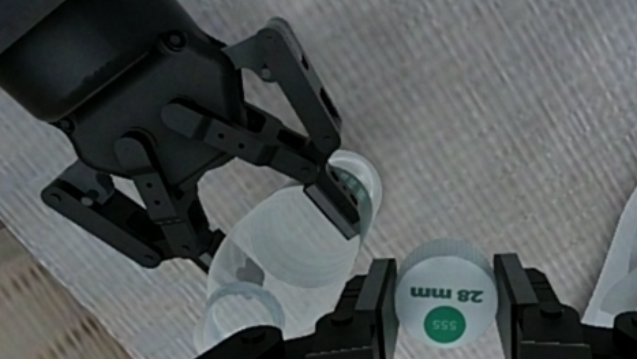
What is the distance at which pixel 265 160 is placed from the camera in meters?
0.245

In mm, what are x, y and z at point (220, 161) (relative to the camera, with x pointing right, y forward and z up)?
(-40, 253, 7)

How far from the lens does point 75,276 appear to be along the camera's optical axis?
0.481 meters

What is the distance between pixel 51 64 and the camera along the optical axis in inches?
8.28

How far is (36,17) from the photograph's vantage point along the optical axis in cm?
17.9

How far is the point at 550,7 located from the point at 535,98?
0.062 m

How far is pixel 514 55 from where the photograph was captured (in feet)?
1.153

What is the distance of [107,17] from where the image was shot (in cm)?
21.0

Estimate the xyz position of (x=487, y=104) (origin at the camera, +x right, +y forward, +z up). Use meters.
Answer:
(0.126, 0.364, 0.055)

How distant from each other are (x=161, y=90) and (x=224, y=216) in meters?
0.208

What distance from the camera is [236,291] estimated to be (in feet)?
0.679

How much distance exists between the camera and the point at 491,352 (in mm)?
411

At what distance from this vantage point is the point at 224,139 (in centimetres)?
24.0

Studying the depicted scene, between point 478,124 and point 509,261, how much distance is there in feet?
0.818

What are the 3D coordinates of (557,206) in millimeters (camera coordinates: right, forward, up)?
(185, 368, -20)

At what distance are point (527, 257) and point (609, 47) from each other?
0.166 metres
